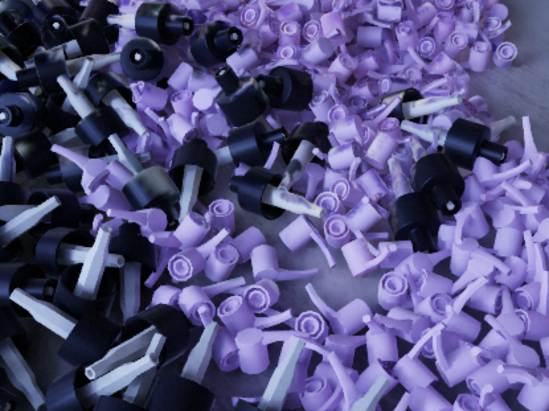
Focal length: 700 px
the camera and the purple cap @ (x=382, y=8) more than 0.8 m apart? No.
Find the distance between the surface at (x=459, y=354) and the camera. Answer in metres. 0.356
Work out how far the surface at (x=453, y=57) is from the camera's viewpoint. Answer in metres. 0.571
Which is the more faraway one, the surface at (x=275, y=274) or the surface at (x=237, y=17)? surface at (x=237, y=17)
